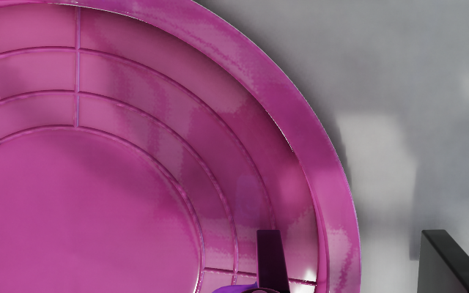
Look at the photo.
Q: I'm trying to aim at the spot at (360, 139) — tell me the sideways and up/down shift.
A: 0.3 centimeters right, then 3.4 centimeters up
Q: The spot at (410, 0): how do the jaws need to move on all three axes to get there?
A: 1.5 centimeters right, then 7.4 centimeters up, then 1.1 centimeters forward
Q: does the tool need to go right to center on the spot at (189, 90)
True or false?
A: false
Q: Given the gripper's current pointing direction, how far ahead of the fingertips is the spot at (360, 139)?
A: 1.1 centimeters
Q: Say whether I should move up or down, in my camera's view, to point at the spot at (189, 90).
A: up
